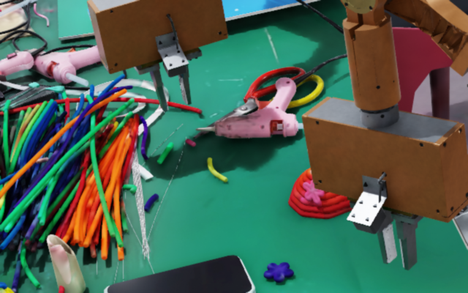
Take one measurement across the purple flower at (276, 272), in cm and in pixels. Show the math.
Physical size ≈ 3.2 cm
Edge pixels: (264, 273), (293, 271)
Size in pixels = √((293 - 264)² + (273 - 271)²) = 29 px
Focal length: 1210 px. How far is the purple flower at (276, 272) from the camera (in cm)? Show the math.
Depth = focal length × physical size / size in pixels = 1210 × 3.2 / 29 = 133.5 cm
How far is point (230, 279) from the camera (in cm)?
130.3
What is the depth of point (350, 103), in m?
1.172
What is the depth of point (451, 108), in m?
2.954
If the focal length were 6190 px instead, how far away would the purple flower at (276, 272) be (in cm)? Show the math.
Depth = focal length × physical size / size in pixels = 6190 × 3.2 / 29 = 683.0 cm
